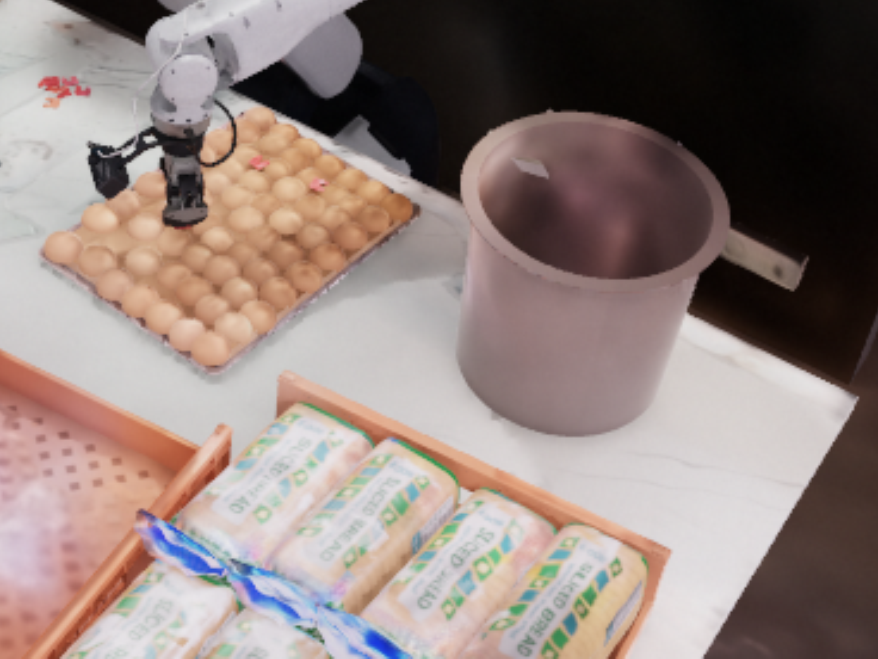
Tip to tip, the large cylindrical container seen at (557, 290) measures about 0.41m.
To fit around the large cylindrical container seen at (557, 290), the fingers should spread 0.29m.
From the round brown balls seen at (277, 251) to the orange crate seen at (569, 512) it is 0.60m.
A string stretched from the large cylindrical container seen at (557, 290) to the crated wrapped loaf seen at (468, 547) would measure 0.32m.
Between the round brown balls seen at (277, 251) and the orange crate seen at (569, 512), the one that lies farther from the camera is the round brown balls.
